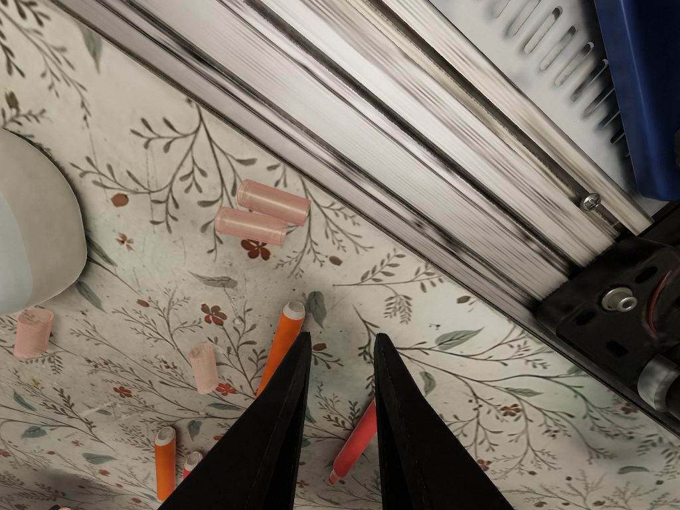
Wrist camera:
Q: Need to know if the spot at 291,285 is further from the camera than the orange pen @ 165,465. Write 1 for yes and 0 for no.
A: 0
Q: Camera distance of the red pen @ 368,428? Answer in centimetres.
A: 18.5
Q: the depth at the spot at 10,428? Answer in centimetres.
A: 22.3
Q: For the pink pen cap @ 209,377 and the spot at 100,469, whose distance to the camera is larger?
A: spot at 100,469
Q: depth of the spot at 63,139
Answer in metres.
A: 0.124
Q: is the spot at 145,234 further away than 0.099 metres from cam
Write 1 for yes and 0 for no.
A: 1
